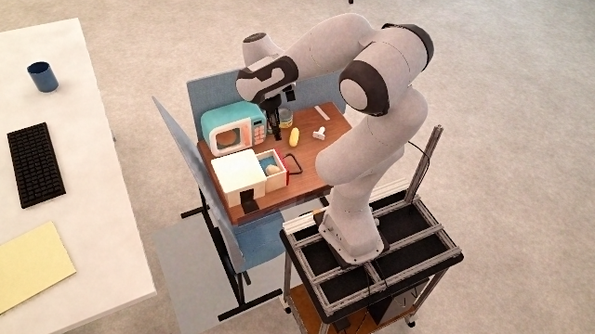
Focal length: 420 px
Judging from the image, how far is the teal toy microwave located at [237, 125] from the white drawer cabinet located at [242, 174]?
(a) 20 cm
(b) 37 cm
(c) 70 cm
(a)
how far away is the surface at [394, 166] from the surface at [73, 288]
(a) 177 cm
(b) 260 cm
(a)
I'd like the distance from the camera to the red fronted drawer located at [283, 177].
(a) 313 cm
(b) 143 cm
(b)
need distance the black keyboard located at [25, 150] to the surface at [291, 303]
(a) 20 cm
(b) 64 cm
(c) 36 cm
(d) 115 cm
(d)
